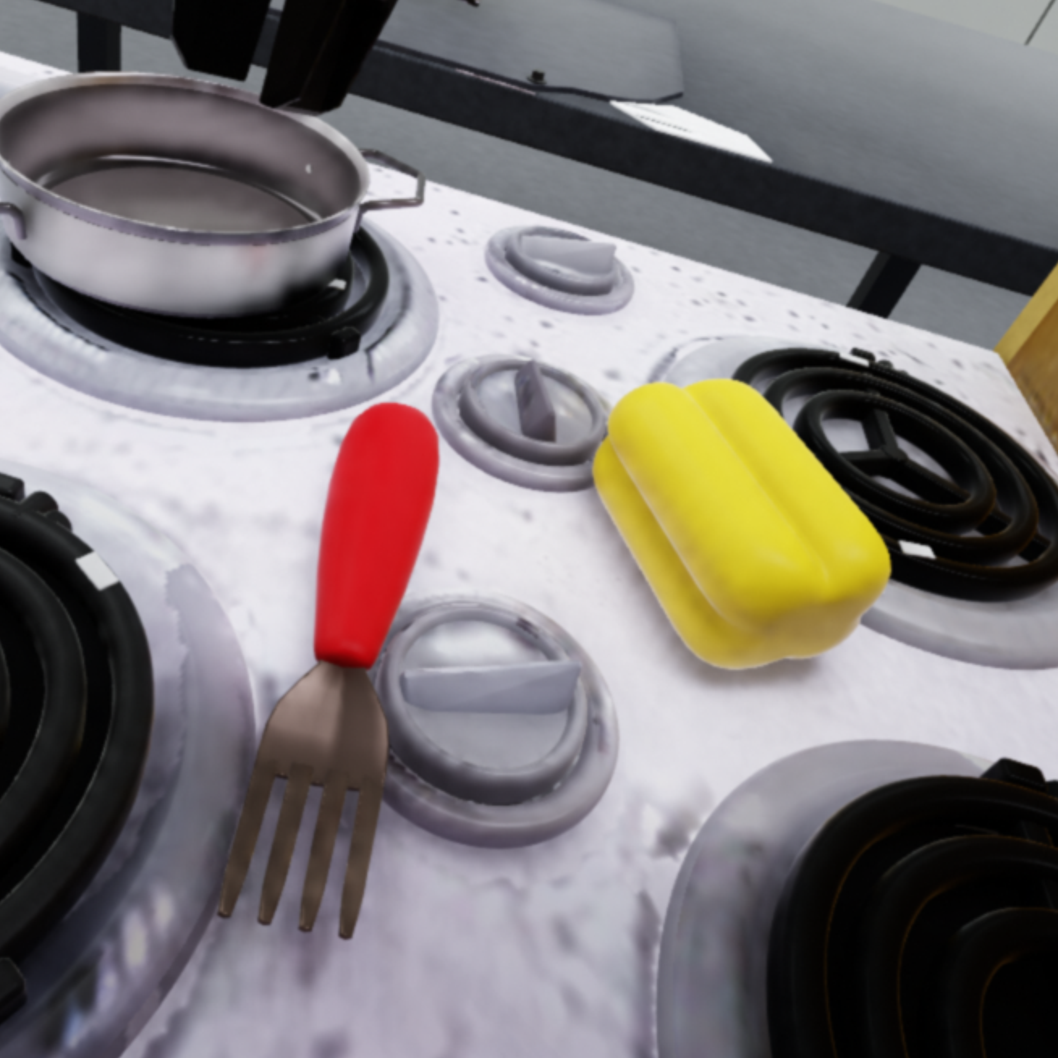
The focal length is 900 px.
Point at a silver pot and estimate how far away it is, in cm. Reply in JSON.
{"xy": [97, 181], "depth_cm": 27.1}
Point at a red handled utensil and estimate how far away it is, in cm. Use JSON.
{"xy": [296, 746], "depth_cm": 15.1}
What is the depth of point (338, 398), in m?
0.23
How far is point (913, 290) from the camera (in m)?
1.73
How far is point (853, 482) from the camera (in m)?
0.24
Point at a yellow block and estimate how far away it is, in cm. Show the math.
Pixel: (767, 515)
Edges: (621, 398), (833, 648)
Apparent span = sqrt((833 - 621)^2 + (648 - 398)^2) = 328 px
Physical span: about 7.0 cm
Distance = focal length * physical span / apparent span = 900 * 7.0 / 328 = 19.2 cm
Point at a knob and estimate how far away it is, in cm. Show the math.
Pixel: (588, 264)
Edges: (484, 249), (634, 290)
Apparent span = sqrt((634 - 484)^2 + (290 - 249)^2) = 156 px
Physical span: about 5.4 cm
Distance = focal length * physical span / apparent span = 900 * 5.4 / 156 = 31.2 cm
